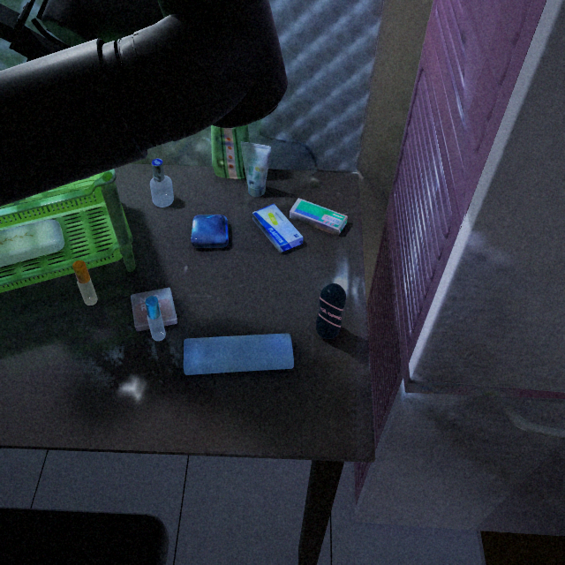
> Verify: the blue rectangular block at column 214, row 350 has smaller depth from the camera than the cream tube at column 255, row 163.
Yep
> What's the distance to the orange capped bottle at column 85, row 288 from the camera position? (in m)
0.930
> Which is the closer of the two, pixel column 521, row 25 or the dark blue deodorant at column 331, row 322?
pixel column 521, row 25
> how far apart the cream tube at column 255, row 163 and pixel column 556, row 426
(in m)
0.706
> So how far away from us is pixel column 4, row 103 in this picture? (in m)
0.373
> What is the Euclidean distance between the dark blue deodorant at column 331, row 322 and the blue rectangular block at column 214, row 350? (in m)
0.185
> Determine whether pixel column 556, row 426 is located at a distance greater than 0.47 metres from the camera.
Yep
